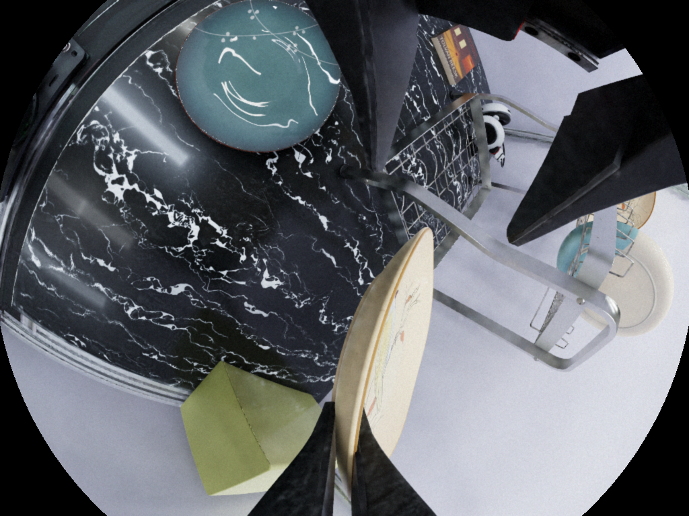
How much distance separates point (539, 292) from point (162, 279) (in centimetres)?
71.9

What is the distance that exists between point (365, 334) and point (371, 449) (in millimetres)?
46

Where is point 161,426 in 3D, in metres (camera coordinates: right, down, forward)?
(-0.344, 0.317, 0.280)

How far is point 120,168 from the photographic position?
0.174 meters

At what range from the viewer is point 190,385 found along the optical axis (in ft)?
1.052

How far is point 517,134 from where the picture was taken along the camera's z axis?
633mm

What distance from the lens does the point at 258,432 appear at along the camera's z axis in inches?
9.80

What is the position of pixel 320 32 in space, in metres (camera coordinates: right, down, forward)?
(-0.032, -0.300, 0.221)

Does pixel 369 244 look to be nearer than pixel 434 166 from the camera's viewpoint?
Yes

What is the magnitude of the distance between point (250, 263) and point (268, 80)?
0.817 feet

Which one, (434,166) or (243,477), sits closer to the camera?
(243,477)

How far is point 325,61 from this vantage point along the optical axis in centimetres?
25.2

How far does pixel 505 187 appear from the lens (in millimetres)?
535

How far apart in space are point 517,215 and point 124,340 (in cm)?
43.8

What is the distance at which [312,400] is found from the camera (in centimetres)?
50.1

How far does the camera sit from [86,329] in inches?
7.30
